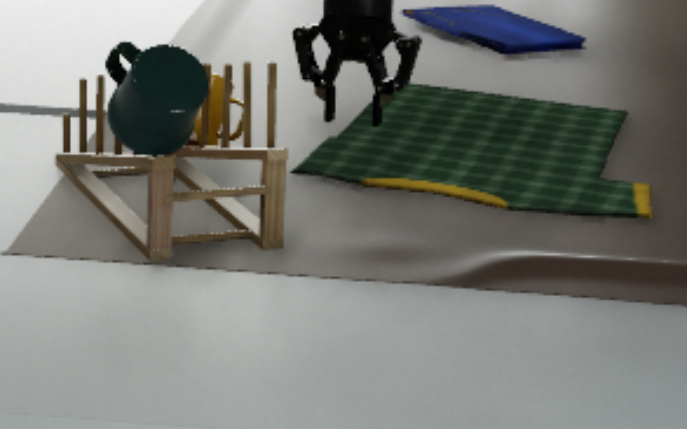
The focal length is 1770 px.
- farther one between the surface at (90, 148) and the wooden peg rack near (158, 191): The surface at (90, 148)
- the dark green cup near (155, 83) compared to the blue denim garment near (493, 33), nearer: The dark green cup
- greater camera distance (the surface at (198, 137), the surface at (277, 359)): The surface at (198, 137)
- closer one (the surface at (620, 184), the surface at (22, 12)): The surface at (620, 184)
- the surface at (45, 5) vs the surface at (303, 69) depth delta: 1.9 feet
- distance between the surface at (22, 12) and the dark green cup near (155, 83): 3.4 feet
